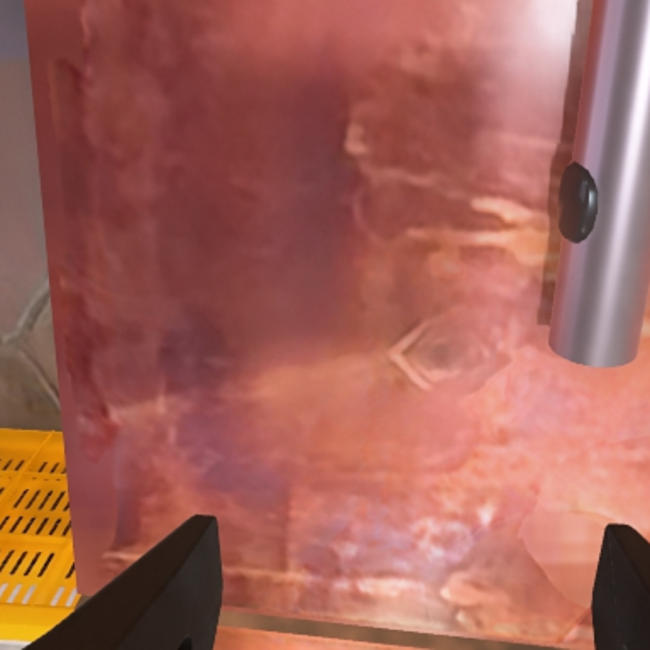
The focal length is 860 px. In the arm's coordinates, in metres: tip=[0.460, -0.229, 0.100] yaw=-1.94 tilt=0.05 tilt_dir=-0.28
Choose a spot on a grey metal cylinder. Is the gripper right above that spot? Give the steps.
Grey metal cylinder: at (635, 78)
Where the gripper would land: (424, 233)
Error right in the picture ≈ 0.043 m
Error up in the picture ≈ 0.044 m
Picture right, in the arm's axes = (cos(yaw), sin(yaw)) = (cos(-1.94), sin(-1.94)) = (-0.361, -0.933)
Picture up, in the arm's axes = (-sin(yaw), cos(yaw)) = (0.933, -0.361)
Move = error right · picture right + error up · picture up = 0.043 · (-0.361, -0.933) + 0.044 · (0.933, -0.361) = (0.026, -0.056) m
Goal = tip + move = (0.460, -0.229) + (0.026, -0.056) = (0.486, -0.285) m
Distance to move = √(0.026² + (-0.056)²) = 0.062 m
Lined up (within 0.02 m)? 0.062 ≥ 0.02, so no
